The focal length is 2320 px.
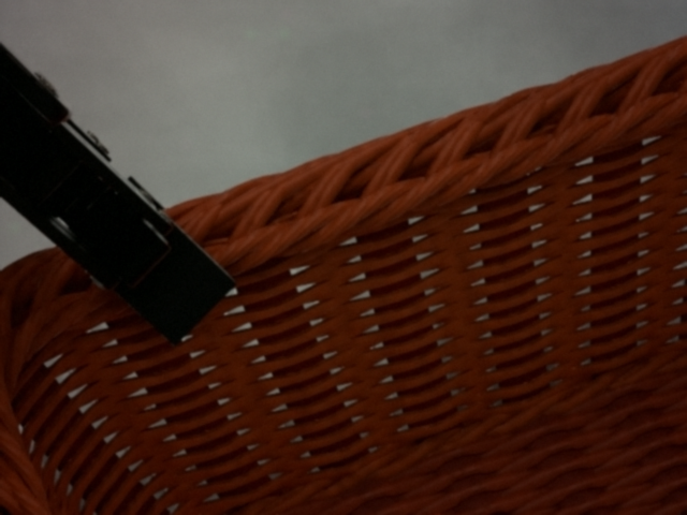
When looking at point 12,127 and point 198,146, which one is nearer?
point 12,127

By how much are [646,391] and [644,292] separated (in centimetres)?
2.6

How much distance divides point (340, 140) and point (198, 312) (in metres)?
0.155

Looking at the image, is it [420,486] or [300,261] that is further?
[420,486]

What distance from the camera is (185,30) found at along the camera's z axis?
65.0 centimetres

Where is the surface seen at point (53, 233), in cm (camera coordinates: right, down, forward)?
(-5.5, -0.5, 44.3)

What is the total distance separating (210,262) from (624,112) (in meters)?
0.102

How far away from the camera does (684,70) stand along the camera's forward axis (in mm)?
521

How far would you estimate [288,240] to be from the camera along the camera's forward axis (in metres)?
0.492

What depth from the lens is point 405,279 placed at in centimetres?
52.6

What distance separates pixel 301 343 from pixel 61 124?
112mm

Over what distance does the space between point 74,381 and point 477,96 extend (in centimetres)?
18.0

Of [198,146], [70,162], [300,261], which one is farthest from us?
[198,146]

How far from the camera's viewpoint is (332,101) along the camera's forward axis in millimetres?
635

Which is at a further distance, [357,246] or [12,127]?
[357,246]

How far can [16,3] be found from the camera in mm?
656

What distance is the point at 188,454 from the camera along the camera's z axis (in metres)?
0.531

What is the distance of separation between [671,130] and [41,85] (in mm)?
167

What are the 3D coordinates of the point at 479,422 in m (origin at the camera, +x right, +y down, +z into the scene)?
(0.033, 0.040, 0.561)

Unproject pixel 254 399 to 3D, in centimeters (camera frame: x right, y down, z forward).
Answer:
(-2.0, 3.2, 52.9)

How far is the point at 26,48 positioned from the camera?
0.645 meters

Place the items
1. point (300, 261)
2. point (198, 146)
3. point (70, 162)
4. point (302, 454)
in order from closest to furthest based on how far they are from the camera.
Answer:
point (70, 162)
point (300, 261)
point (302, 454)
point (198, 146)

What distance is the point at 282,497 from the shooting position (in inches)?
21.59
